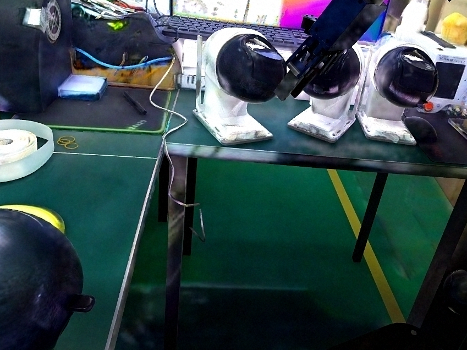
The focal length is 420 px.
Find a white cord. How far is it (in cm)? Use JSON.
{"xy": [172, 61], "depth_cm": 84.9}
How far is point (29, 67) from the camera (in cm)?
67.3
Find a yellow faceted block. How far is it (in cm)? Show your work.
Position in the image: (459, 33)
Opposite edges: (453, 43), (459, 13)
Apparent span = sqrt((459 - 453)^2 + (43 - 13)^2) = 31 px
Physical span ≈ 7.1 cm
Depth = focal length * physical span / apparent span = 420 * 7.1 / 31 = 96.2 cm
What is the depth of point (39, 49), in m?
0.676
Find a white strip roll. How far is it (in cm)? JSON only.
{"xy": [12, 162], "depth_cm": 53.8}
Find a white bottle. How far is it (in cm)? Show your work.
Position in the image: (414, 23)
Opposite edges: (401, 14), (426, 22)
Apparent span = sqrt((426 - 401)^2 + (22 - 14)^2) = 26 px
Physical span ≈ 7.0 cm
Depth = focal length * physical span / apparent span = 420 * 7.0 / 26 = 113.1 cm
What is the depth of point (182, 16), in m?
1.019
